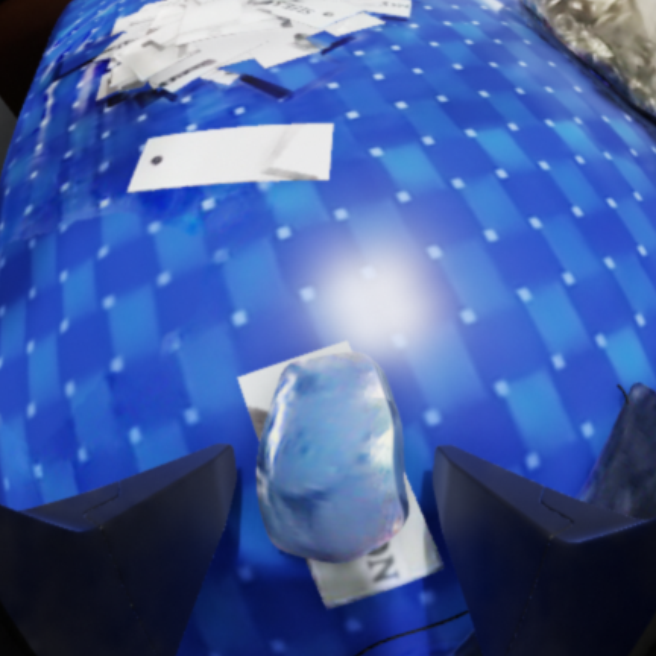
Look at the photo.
depth reading for the spot at pixel (641, 510): 83 mm
depth reading for the spot at pixel (591, 591): 29 mm
depth reading for the spot at pixel (515, 556): 47 mm
depth reading for the spot at pixel (459, 459): 77 mm
